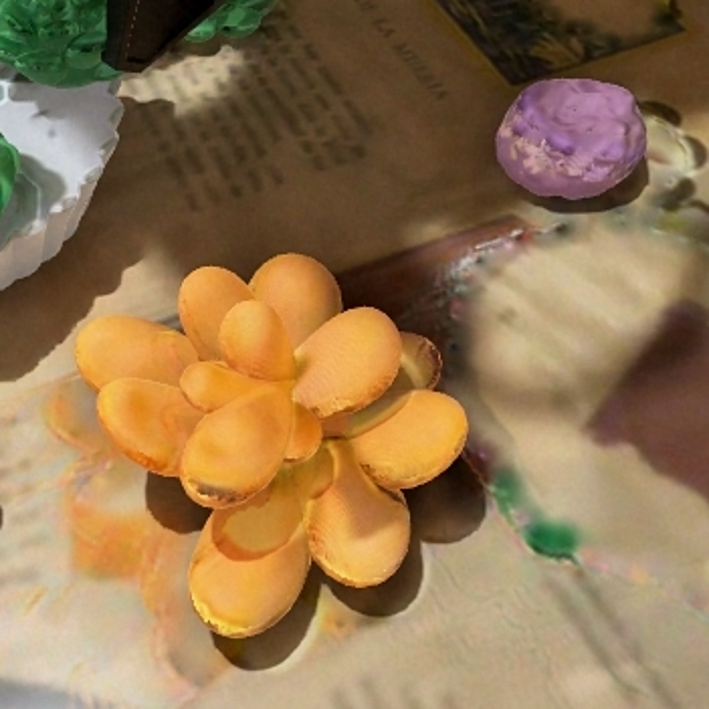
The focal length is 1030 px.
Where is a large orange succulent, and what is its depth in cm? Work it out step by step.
Position in the image: (338, 386)
Edge pixels: (208, 266), (367, 585)
Span in the image = √((367 − 208)² + (585 − 266)²) = 356 px
True span ≈ 5.0 cm
Depth = focal length × true span ÷ span in the image = 1030 × 5.0 ÷ 356 = 14.5 cm
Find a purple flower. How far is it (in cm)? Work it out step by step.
Position in the image: (542, 134)
Edge pixels: (495, 139), (648, 139)
Span in the image = 648 − 495 = 153 px
True span ≈ 2.7 cm
Depth = focal length × true span ÷ span in the image = 1030 × 2.7 ÷ 153 = 18.2 cm
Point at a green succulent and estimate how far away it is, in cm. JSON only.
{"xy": [67, 45], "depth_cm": 17.6}
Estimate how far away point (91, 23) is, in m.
0.179
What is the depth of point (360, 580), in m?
0.137
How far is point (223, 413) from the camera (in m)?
0.139
